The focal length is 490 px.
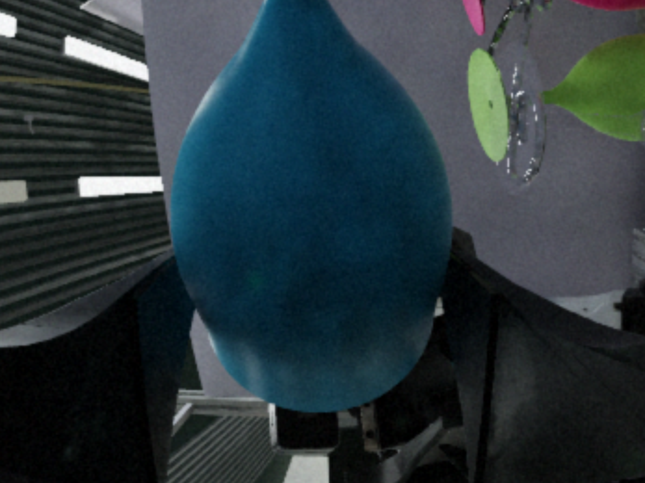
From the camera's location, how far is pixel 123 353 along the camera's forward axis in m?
0.102

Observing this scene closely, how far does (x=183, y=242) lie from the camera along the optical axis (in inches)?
4.37

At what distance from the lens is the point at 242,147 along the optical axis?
0.296 feet

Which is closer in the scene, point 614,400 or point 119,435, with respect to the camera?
point 614,400

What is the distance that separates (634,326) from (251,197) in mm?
533

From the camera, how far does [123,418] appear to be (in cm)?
10.0

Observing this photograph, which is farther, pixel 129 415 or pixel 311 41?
pixel 129 415

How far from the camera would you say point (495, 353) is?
10.5 cm

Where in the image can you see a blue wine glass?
[339, 262]

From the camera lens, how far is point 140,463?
107 mm

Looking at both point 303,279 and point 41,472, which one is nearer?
point 41,472

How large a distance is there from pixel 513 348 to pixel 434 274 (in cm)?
2.9

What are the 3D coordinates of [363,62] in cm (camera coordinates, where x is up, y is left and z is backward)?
(3.4, -0.8, -9.0)

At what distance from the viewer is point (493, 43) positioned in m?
0.288

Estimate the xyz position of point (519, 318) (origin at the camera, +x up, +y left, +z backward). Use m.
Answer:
(-0.015, -0.039, -0.092)

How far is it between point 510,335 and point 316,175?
0.170 ft

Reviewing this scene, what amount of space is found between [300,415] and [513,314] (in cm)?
24.8

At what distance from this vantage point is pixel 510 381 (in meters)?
0.096
